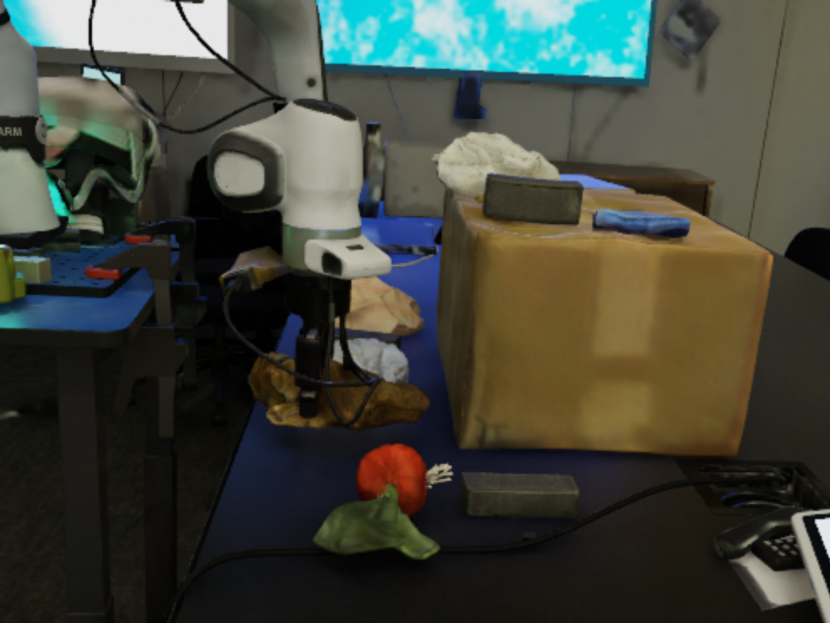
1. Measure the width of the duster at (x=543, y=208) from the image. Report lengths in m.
0.053 m.
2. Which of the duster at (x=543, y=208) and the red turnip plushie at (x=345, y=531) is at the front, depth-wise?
The red turnip plushie.
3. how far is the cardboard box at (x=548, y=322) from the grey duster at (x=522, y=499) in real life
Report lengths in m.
0.242 m.
